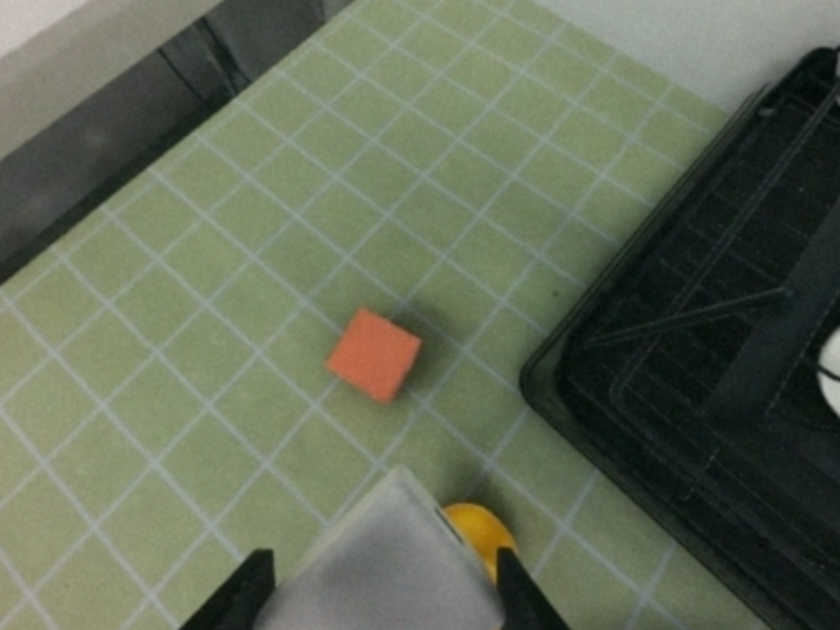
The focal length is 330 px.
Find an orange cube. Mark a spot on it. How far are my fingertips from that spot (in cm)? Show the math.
Where the fingertips would meet: pixel (384, 574), depth ≈ 10.0 cm
Orange cube: pixel (367, 351), depth ≈ 16.1 cm
Forward = object depth - fingertip depth = 16.1 - 10.0 = 6.1 cm
Right of the fingertips ≈ -1.4 cm
Down from the fingertips ≈ -5.8 cm
Straight-line distance = sqrt(forward^2 + right^2 + down^2) = sqrt(6.1^2 + (-1.4)^2 + (-5.8)^2) = 8.5 cm
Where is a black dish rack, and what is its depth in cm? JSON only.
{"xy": [699, 295], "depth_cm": 19.2}
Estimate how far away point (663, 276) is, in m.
0.20
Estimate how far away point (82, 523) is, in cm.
17.4
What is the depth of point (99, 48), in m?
0.23
